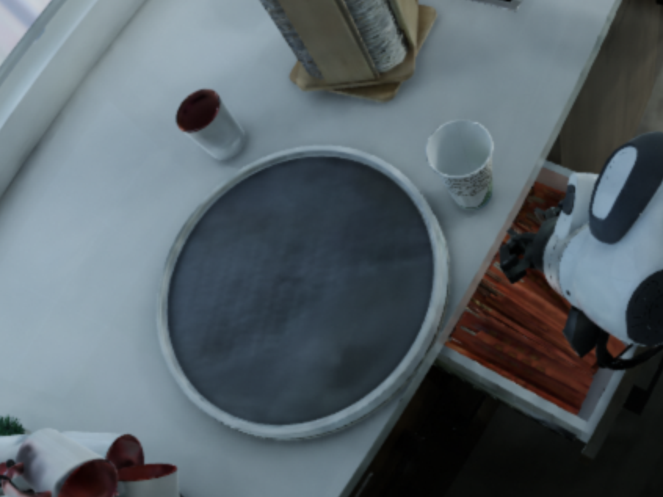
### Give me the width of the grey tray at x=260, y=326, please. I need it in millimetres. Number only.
457

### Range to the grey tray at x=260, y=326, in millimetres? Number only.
907

